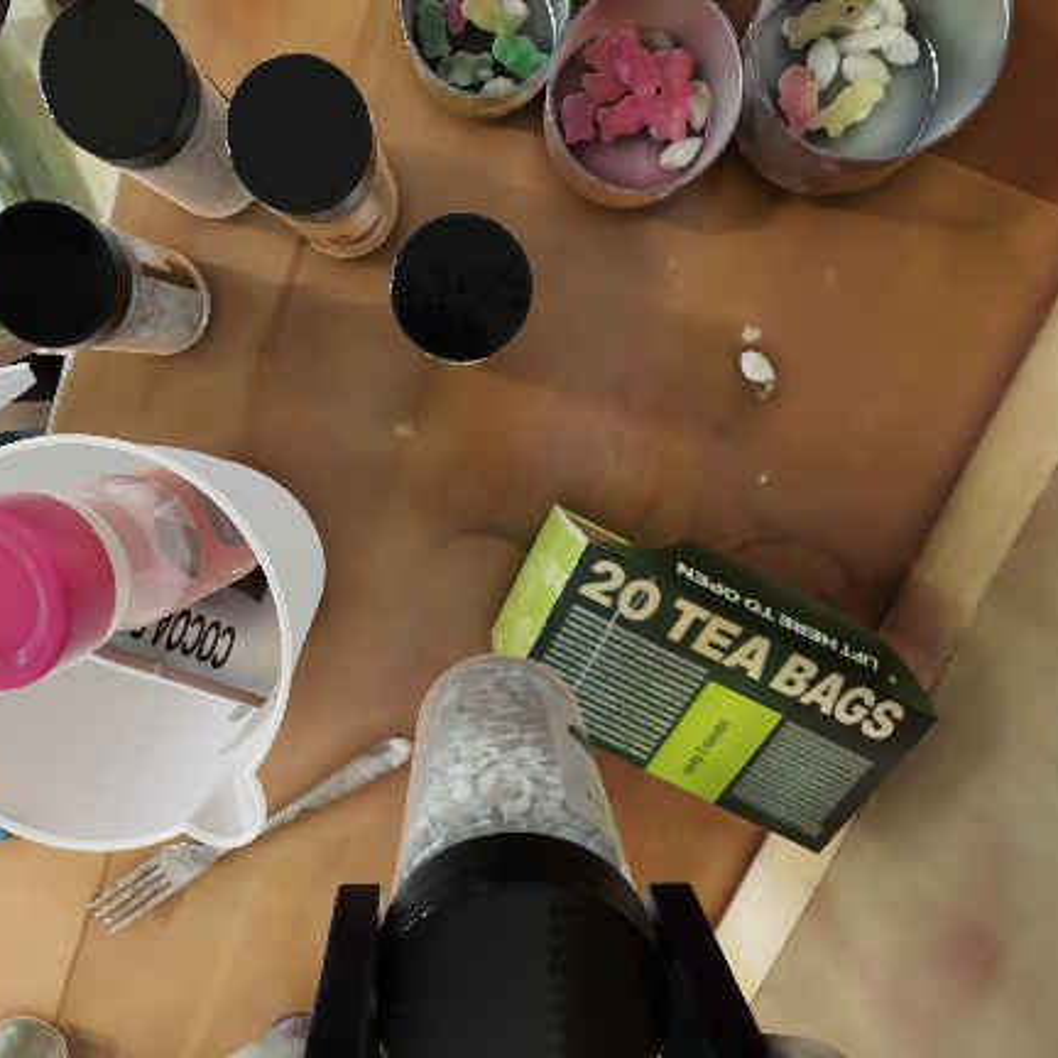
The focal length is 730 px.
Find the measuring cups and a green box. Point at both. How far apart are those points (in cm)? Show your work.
Measuring cups: at (968, 40), depth ≈ 26.3 cm
Green box: at (672, 664), depth ≈ 25.3 cm
Offset across the image ≈ 24.9 cm
Depth offset = 26.3 − 25.3 = 1.0 cm
Total distance = √(offset across the image² + depth offset²) = √(24.9² + 1.0²) = 24.9 cm
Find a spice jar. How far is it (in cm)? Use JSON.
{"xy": [525, 860], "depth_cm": 10.9}
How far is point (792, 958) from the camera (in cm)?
31.6
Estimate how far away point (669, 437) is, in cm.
32.4
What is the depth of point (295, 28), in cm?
29.4
